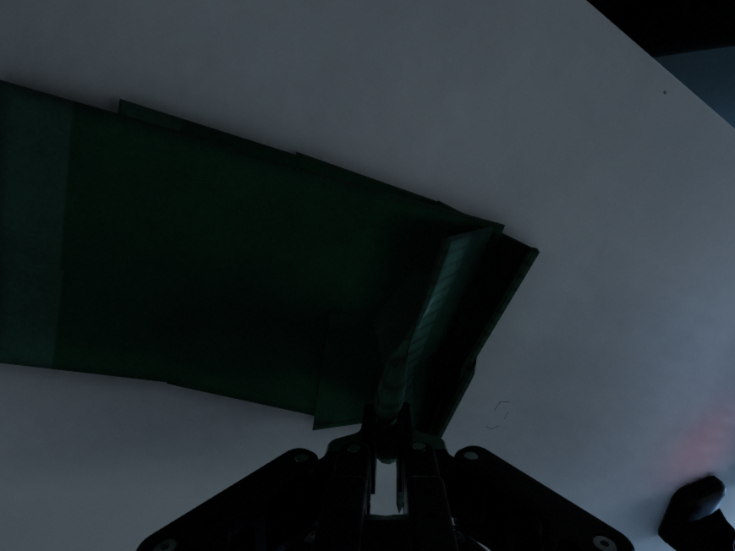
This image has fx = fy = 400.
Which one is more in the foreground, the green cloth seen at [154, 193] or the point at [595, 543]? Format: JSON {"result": "point at [595, 543]"}
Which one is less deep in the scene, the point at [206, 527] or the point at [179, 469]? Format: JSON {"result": "point at [206, 527]"}
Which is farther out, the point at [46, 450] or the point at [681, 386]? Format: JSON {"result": "point at [681, 386]"}
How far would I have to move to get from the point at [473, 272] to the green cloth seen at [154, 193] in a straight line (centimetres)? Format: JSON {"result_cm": 17}
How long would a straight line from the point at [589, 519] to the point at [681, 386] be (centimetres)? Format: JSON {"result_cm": 40}
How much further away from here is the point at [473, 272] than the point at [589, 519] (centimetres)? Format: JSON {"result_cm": 13}
